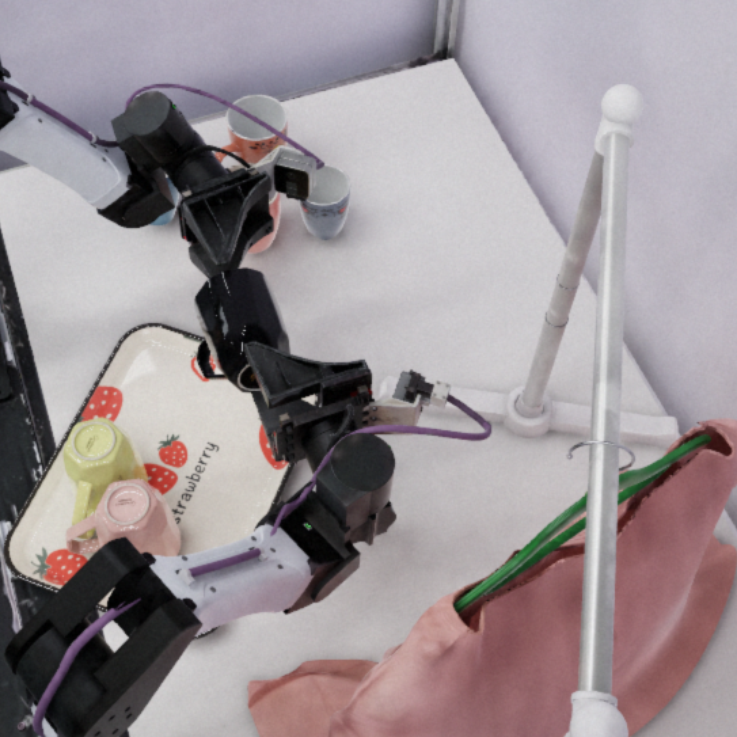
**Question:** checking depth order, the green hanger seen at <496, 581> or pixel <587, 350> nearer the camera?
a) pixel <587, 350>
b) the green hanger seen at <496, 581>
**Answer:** b

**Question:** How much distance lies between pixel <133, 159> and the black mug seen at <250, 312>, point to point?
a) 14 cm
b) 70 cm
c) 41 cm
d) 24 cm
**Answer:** d

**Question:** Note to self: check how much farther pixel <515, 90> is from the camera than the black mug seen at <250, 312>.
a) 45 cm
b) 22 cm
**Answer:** a

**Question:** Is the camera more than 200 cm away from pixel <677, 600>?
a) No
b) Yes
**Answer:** a

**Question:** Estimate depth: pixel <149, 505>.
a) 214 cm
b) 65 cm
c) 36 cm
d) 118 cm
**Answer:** d

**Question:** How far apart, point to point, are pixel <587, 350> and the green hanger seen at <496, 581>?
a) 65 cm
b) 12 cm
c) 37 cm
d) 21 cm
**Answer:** a

